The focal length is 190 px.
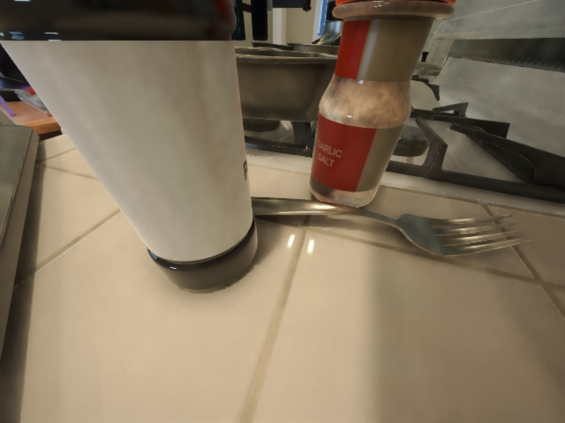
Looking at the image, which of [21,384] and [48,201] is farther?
[48,201]

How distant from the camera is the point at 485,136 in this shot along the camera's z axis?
19.9cm

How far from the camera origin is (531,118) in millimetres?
285

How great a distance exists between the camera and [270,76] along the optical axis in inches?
6.15

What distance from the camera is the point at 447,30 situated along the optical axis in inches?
19.74

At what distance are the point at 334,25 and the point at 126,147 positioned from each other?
3.215 feet

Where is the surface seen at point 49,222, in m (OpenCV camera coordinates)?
(-0.131, 0.006, 0.108)

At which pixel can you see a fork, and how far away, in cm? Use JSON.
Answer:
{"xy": [423, 237], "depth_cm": 10.3}

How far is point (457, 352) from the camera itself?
0.222 ft

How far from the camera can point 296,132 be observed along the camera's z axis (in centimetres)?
21.0

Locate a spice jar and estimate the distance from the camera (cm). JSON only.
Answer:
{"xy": [379, 62], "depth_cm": 7.5}

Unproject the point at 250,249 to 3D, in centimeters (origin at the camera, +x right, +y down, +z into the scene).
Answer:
(-1.4, 1.6, 8.3)

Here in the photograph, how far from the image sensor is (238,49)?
0.985 ft

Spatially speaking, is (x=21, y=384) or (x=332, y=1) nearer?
(x=21, y=384)

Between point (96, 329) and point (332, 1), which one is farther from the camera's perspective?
point (332, 1)

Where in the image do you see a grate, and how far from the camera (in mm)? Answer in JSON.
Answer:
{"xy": [538, 176], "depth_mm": 173}

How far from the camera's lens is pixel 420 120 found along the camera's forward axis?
23.0cm

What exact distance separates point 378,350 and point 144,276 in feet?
0.323

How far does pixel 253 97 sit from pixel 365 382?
19.7cm

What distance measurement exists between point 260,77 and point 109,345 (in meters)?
0.185
